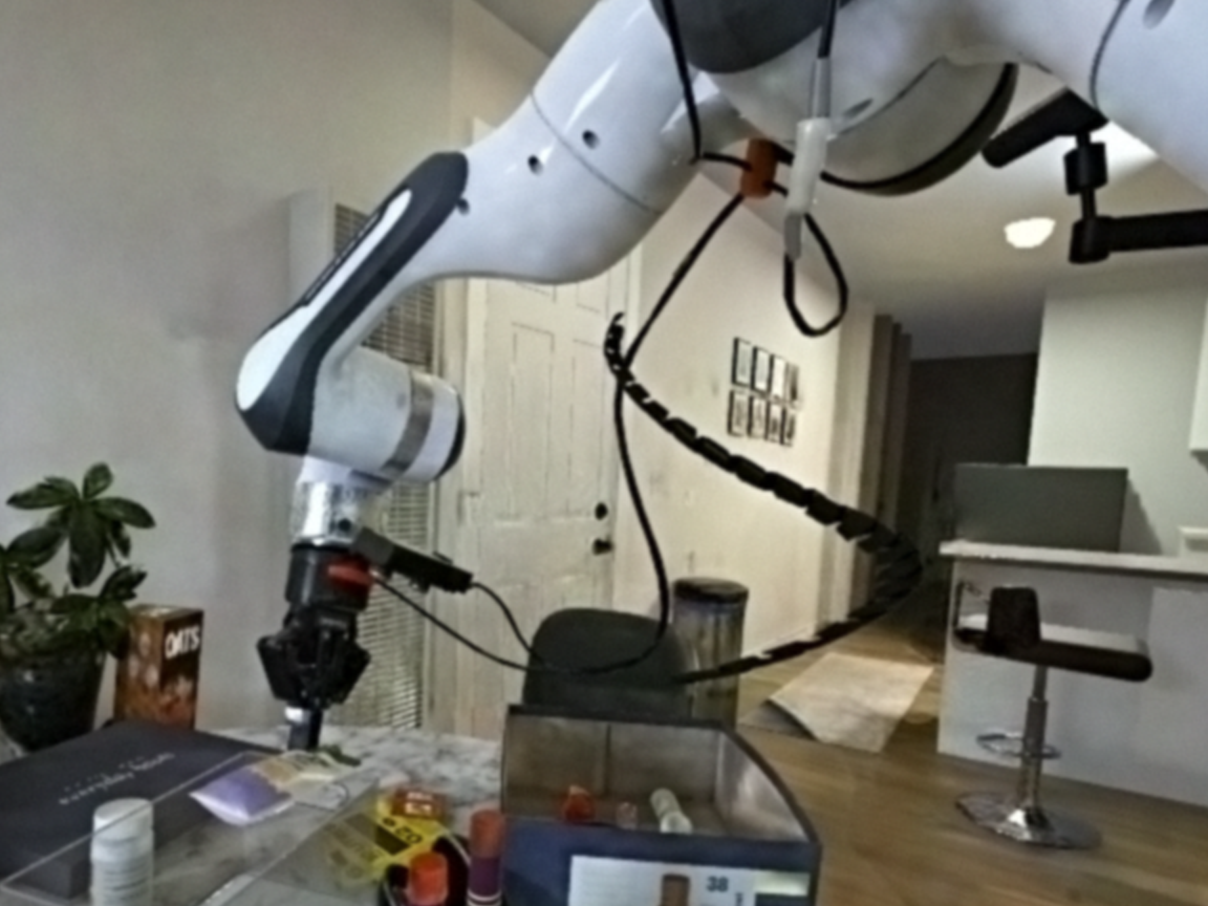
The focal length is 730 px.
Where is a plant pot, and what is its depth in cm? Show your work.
Location: (26, 674)
Edges: (22, 489), (97, 702)
Size in pixels = √((97 - 22)² + (702 - 489)²) = 226 px
Real size ≈ 34.3 cm
Distance = focal length · real size / size in pixels = 730 · 34.3 / 226 = 110.8 cm
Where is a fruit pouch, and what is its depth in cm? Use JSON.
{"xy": [286, 774], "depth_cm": 53.4}
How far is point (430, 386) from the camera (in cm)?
58.2
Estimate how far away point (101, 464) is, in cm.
113.9
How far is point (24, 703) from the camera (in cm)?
105.3
